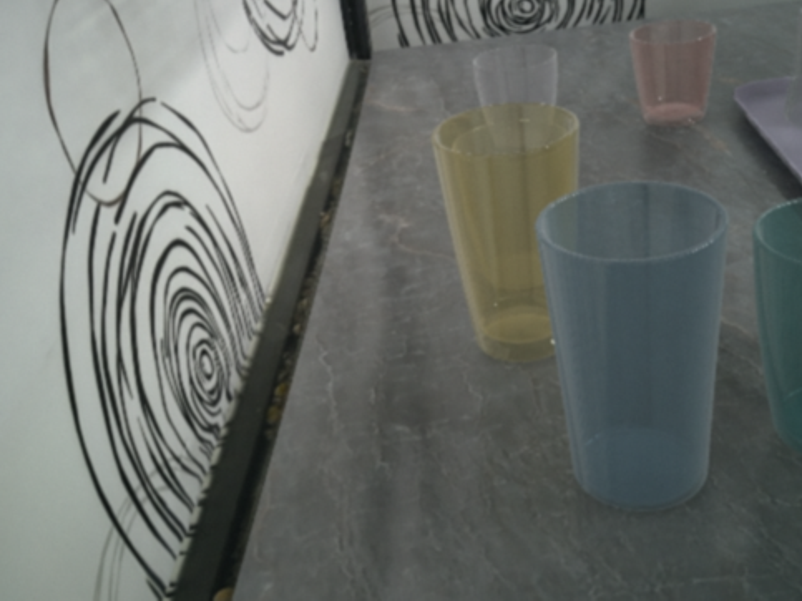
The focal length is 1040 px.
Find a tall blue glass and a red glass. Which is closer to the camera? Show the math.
Tall blue glass: at (653, 336), depth: about 44.7 cm
Red glass: at (669, 47), depth: about 88.5 cm
Compare the depths: 44.7 < 88.5
Answer: tall blue glass
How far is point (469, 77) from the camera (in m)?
1.143
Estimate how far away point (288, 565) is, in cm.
50.2
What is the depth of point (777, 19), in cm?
116.4
